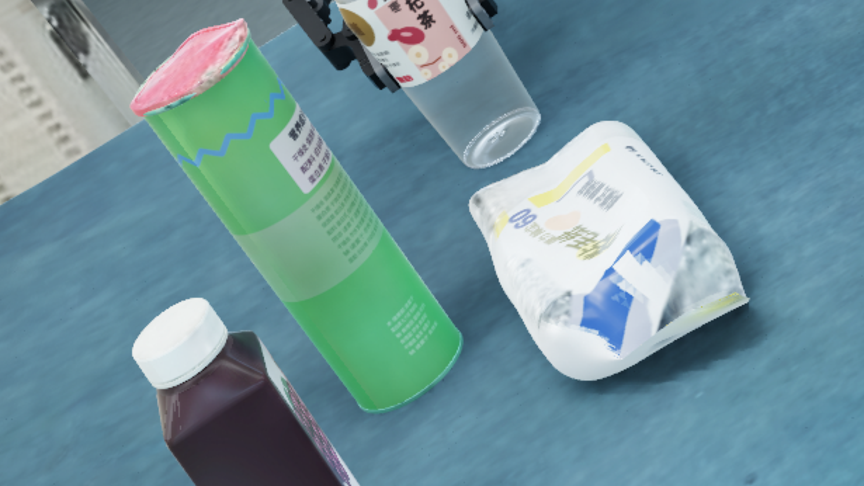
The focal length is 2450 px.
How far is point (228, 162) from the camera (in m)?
1.19
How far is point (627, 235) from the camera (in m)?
1.18
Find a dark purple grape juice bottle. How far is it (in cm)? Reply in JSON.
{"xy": [203, 410], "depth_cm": 107.3}
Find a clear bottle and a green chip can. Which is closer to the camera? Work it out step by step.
Clear bottle: at (447, 63), depth ≈ 140.5 cm
Green chip can: at (245, 155), depth ≈ 119.3 cm
Depths: 119.3 < 140.5
Answer: green chip can
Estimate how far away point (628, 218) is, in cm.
119.2
